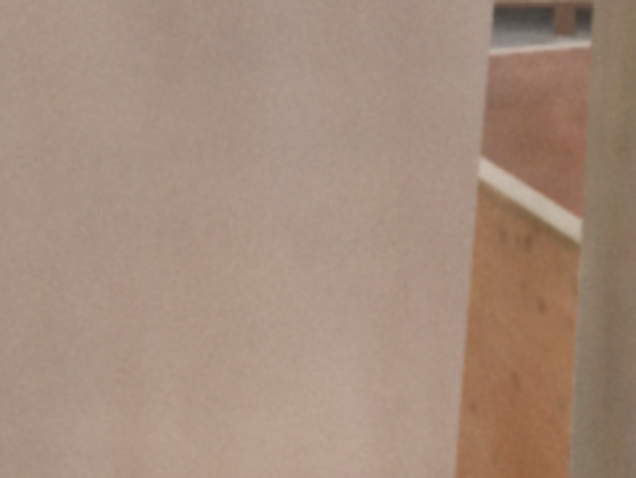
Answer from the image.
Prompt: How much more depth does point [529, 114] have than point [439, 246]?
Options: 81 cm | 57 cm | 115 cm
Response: 57 cm

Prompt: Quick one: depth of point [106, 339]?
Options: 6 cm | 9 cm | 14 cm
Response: 9 cm

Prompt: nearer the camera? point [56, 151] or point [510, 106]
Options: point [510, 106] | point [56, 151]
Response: point [56, 151]

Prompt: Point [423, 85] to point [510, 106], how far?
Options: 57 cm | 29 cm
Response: 57 cm

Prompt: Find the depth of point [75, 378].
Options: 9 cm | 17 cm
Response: 9 cm

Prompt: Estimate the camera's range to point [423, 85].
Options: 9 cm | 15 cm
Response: 9 cm

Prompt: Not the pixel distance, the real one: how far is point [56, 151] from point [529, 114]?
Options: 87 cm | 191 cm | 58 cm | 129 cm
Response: 58 cm

